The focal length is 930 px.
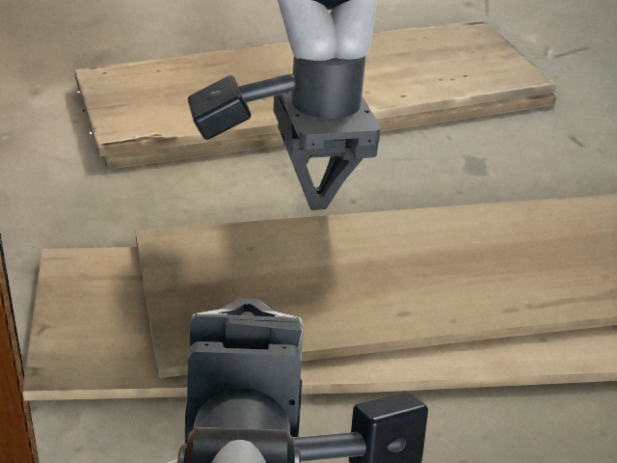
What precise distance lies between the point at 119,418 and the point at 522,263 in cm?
34.9

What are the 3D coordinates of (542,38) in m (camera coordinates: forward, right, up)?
(1.124, 0.281, 0.232)

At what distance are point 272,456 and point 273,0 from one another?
80.7 centimetres

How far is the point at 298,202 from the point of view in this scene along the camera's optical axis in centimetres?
84.8

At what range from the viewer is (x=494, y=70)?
1014 mm

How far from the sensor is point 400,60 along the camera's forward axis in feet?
3.329

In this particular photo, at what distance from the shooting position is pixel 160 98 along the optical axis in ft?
3.017

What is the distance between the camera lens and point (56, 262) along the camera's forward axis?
2.451 ft

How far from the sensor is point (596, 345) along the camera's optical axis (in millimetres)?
726

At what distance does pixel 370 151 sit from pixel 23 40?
0.484 metres

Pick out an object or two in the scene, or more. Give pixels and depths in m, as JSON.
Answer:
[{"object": "light wooden plank", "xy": [108, 160], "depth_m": 0.854}]

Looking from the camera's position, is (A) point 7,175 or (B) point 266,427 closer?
(B) point 266,427

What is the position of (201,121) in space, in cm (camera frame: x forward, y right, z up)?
(71.4, -8.2, 8.4)

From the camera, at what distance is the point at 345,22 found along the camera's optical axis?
709 millimetres

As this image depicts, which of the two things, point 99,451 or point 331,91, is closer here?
point 99,451

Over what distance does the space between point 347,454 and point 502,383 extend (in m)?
0.201

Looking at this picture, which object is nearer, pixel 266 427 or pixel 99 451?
pixel 266 427

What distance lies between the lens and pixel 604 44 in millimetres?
1123
